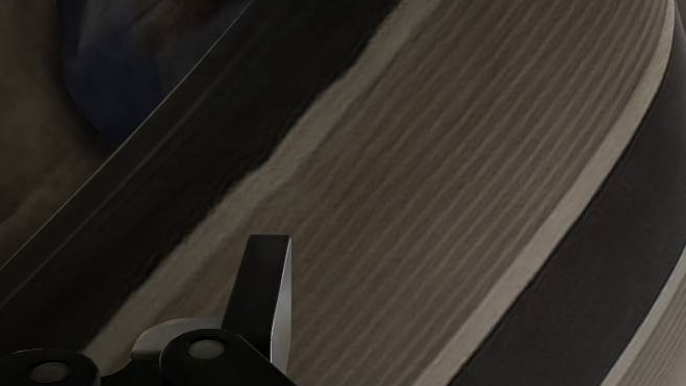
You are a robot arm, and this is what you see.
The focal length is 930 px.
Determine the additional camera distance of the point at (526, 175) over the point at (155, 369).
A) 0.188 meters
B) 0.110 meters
A)
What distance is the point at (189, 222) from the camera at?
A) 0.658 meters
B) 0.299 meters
B)
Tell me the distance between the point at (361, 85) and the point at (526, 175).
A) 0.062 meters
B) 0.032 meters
A)
